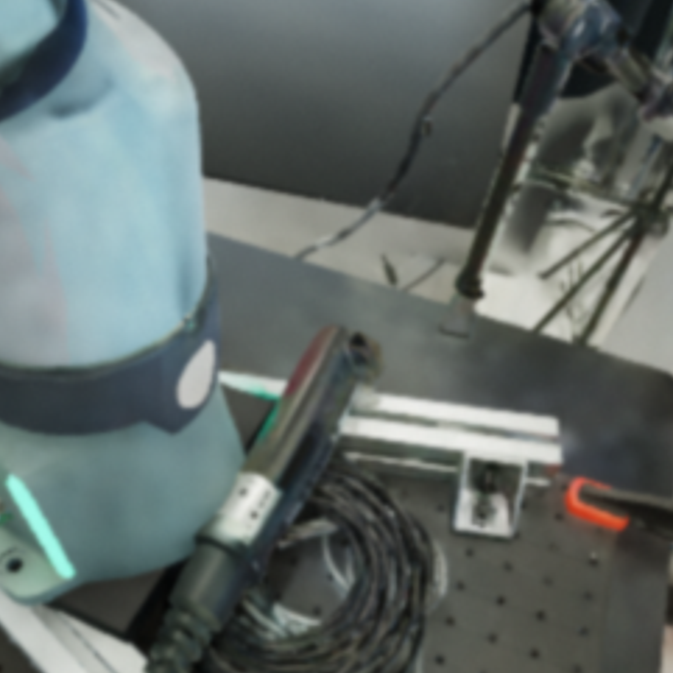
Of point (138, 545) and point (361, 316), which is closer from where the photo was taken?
point (138, 545)

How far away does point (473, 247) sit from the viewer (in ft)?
1.929

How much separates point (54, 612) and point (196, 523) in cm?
9.5

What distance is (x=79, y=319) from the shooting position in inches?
9.20

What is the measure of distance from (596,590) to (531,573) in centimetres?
4.0

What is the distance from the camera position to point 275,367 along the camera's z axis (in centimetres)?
54.5

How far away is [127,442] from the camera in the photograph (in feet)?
0.923

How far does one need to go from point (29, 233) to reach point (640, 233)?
1363 millimetres

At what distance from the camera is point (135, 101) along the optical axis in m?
0.201

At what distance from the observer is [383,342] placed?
579 millimetres

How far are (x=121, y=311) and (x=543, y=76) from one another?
0.372 meters

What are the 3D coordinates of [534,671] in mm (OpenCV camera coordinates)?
(114, 194, 370)

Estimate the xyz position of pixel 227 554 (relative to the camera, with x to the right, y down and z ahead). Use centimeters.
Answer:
(-5.7, 11.3, 33.1)

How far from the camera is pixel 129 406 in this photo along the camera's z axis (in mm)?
264

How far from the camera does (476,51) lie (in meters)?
0.520

